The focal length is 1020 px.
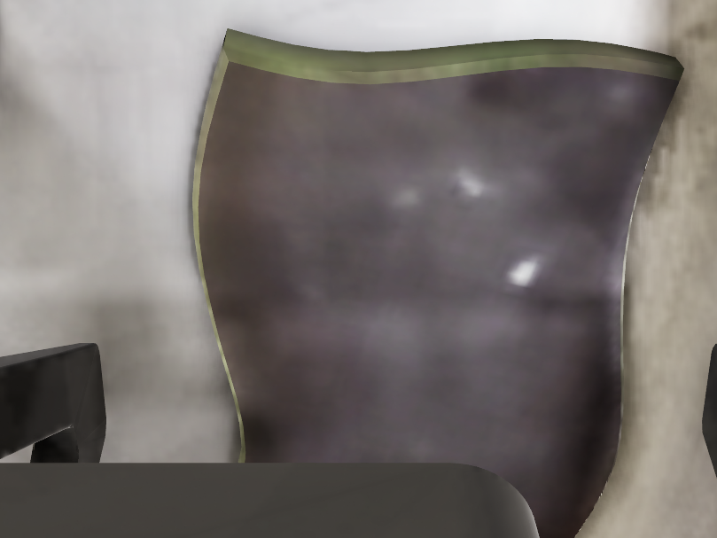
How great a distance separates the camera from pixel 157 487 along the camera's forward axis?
0.063m

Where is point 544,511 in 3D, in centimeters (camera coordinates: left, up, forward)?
(-3.6, -4.7, 19.9)

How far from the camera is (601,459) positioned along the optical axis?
0.191 m

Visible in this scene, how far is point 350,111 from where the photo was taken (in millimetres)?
150

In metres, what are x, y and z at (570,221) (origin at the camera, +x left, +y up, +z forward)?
(-0.034, 0.008, 0.162)

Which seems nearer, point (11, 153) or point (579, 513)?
point (11, 153)

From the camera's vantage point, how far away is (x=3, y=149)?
0.540 ft

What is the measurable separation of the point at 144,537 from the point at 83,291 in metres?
0.125

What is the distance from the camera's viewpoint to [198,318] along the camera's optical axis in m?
0.183

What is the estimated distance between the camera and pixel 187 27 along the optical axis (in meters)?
0.153

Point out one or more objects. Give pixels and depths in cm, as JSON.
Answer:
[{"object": "dark scouring sponge", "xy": [500, 249], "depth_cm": 16.4}]

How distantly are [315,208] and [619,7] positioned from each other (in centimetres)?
5.5

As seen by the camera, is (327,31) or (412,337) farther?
(412,337)

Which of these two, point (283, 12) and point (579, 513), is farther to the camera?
point (579, 513)

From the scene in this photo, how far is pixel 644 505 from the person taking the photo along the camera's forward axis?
0.200 metres

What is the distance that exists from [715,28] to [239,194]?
0.075m

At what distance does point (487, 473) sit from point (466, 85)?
0.305ft

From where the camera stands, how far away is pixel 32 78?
0.158 meters
